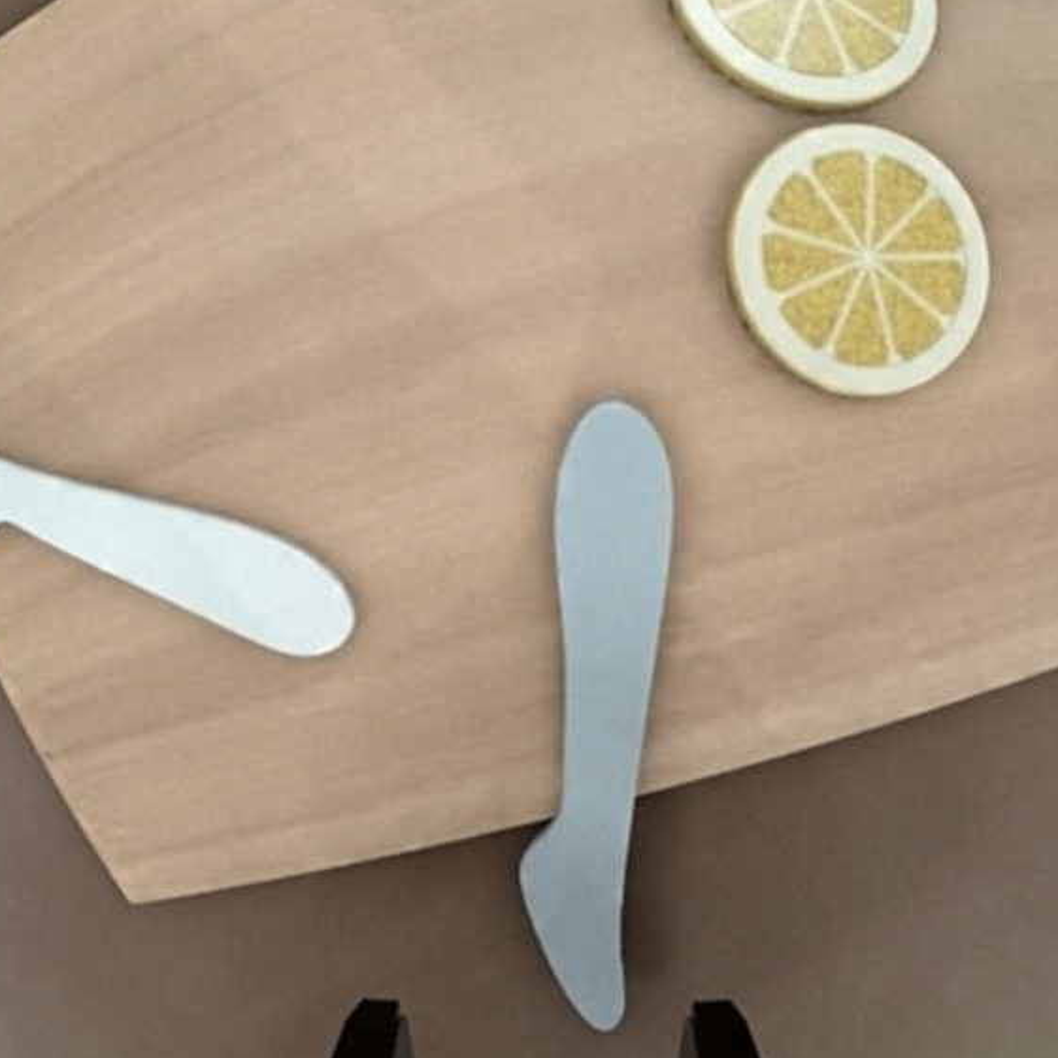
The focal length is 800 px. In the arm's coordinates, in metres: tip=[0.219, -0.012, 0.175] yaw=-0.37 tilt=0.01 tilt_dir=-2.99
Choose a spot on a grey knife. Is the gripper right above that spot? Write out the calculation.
Grey knife: pixel (611, 679)
Spot straight below the gripper: (551, 743)
Gap right in the image ≈ 0.013 m
Gap up in the image ≈ 0.018 m
Image right, in the arm's axes = (cos(yaw), sin(yaw)) = (cos(-0.37), sin(-0.37)) = (0.932, -0.362)
Image up, in the arm's axes = (-sin(yaw), cos(yaw)) = (0.362, 0.932)
Move = gap right · image right + gap up · image up = 0.013 · (0.932, -0.362) + 0.018 · (0.362, 0.932) = (0.019, 0.012) m
New position = tip + move = (0.219, -0.012) + (0.019, 0.012) = (0.238, 0.000) m
Distance to move = √(0.019² + 0.012²) = 0.022 m
Lined up (within 0.02 m)? 0.022 ≥ 0.02, so no
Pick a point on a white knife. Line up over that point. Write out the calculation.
White knife: pixel (134, 540)
Spot straight below the gripper: (551, 743)
Gap right in the image ≈ -0.097 m
Gap up in the image ≈ 0.053 m
Image right, in the arm's axes = (cos(yaw), sin(yaw)) = (cos(-0.37), sin(-0.37)) = (0.932, -0.362)
Image up, in the arm's axes = (-sin(yaw), cos(yaw)) = (0.362, 0.932)
Move = gap right · image right + gap up · image up = -0.097 · (0.932, -0.362) + 0.053 · (0.362, 0.932) = (-0.071, 0.085) m
New position = tip + move = (0.219, -0.012) + (-0.071, 0.085) = (0.148, 0.073) m
Distance to move = √((-0.071)² + 0.085²) = 0.111 m
Already lined up (within 0.02 m)? 0.111 ≥ 0.02, so no
